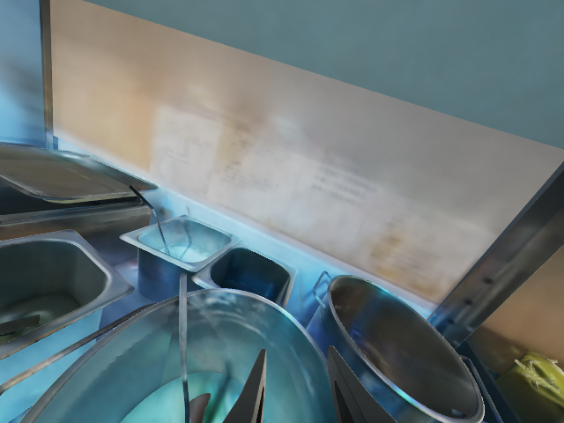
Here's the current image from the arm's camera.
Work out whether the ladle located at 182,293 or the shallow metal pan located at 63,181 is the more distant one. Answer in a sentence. Seen from the camera, of the ladle located at 182,293 and the shallow metal pan located at 63,181 the further one is the shallow metal pan.
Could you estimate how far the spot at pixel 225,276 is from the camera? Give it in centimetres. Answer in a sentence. The estimated depth of the spot at pixel 225,276 from the camera is 41.2 centimetres.
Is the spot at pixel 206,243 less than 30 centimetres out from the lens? No.
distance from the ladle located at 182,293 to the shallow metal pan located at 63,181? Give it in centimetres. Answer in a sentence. Measured in 3D, the distance from the ladle located at 182,293 to the shallow metal pan located at 63,181 is 42.9 centimetres.
